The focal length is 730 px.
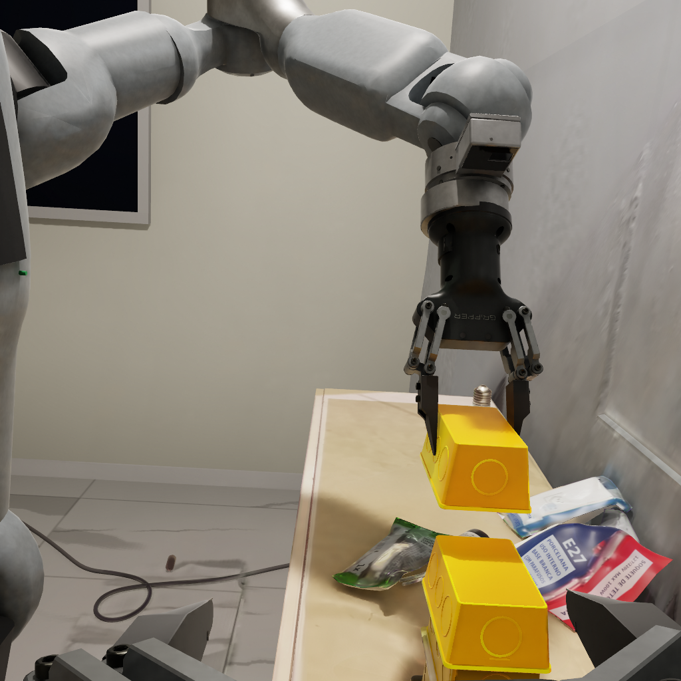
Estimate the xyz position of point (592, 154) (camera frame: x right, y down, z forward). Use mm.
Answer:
(371, -274, 1075)

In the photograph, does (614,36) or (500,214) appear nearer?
(500,214)

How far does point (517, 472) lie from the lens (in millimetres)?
509

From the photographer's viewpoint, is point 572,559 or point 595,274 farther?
point 595,274

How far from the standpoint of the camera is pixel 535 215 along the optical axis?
1.336 metres

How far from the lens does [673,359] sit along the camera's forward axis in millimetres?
783

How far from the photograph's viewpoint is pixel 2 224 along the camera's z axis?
434 millimetres

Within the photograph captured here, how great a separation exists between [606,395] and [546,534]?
267 mm

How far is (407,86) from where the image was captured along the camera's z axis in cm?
66.5

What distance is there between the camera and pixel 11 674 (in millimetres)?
1803

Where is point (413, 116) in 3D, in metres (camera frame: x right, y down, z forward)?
(0.064, -0.197, 0.640)

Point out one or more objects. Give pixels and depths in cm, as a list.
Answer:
- yellow junction box (479, 579): 47.8 cm

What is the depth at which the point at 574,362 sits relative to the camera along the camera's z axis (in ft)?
3.498

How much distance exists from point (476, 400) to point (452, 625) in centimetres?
61.2

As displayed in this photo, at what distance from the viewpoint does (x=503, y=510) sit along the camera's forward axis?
0.511m

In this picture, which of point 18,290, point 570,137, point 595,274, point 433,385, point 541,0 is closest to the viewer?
point 18,290

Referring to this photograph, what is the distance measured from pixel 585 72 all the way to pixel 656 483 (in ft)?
2.217

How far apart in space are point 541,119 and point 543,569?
0.917m
